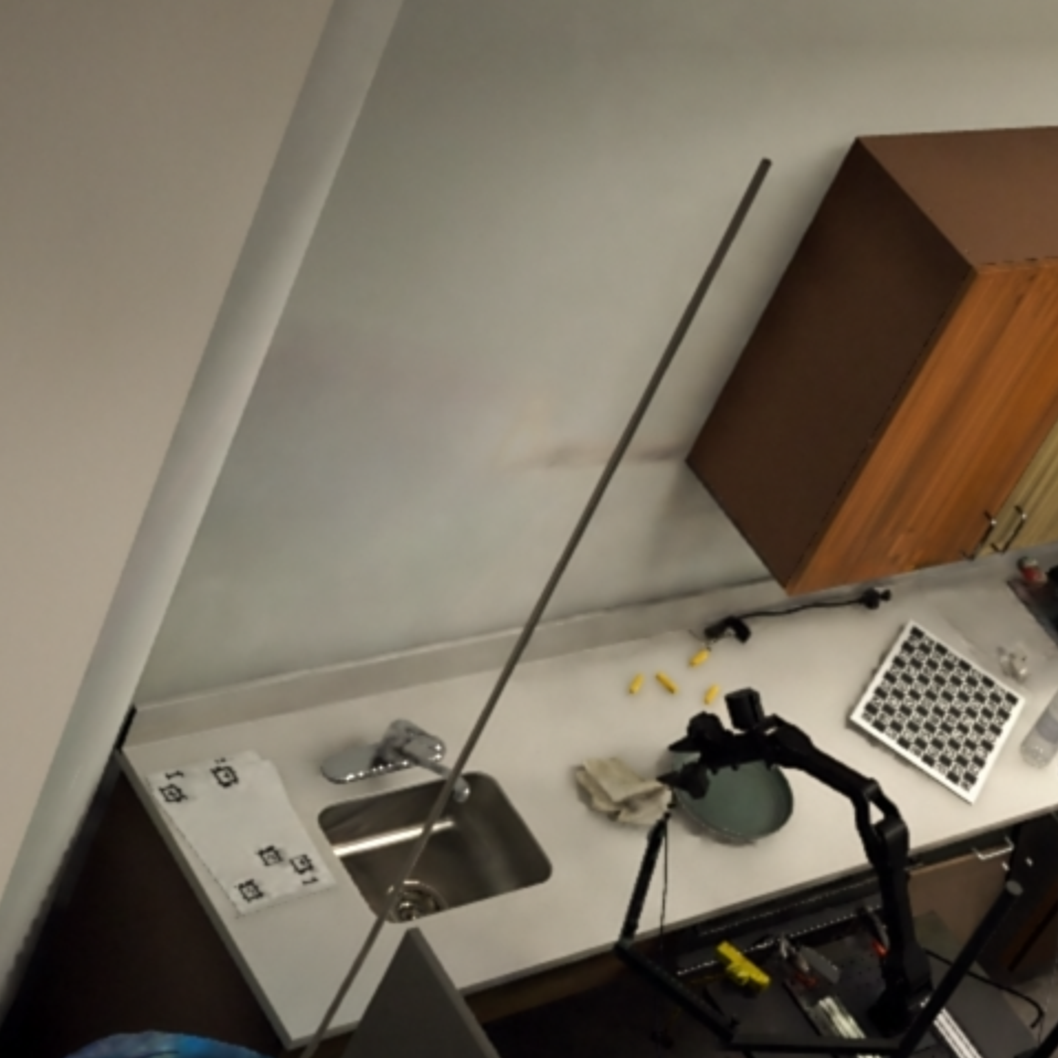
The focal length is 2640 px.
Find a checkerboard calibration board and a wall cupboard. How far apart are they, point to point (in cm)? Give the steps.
Checkerboard calibration board: pixel (939, 690), depth ≈ 545.5 cm
Wall cupboard: pixel (904, 239), depth ≈ 436.4 cm
Offset in the image plane ≈ 84.4 cm
Depth offset = 545.5 − 436.4 = 109.1 cm
Total distance = √(offset in the image plane² + depth offset²) = √(84.4² + 109.1²) = 137.9 cm
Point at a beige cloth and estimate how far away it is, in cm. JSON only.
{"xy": [639, 800], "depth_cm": 482.8}
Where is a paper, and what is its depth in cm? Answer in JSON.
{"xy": [233, 800], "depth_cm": 447.2}
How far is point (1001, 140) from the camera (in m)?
4.62
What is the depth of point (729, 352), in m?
4.68
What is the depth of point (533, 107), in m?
3.89
